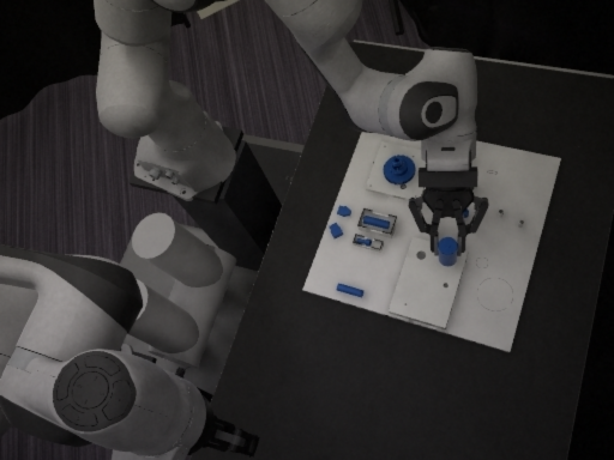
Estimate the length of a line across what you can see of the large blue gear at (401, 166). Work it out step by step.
True span: about 6.4 cm
Opposite edges: (388, 180), (411, 158)
Apparent span = sqrt((411 - 388)^2 + (180 - 158)^2) = 32 px
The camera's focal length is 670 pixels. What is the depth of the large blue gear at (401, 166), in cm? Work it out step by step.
Depth = focal length * true span / apparent span = 670 * 6.4 / 32 = 134.0 cm
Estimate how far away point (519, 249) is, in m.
1.195
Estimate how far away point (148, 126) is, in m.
1.051
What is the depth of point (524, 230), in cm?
120.7
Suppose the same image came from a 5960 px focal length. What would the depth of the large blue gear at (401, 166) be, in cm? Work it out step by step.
Depth = focal length * true span / apparent span = 5960 * 6.4 / 32 = 1192.0 cm
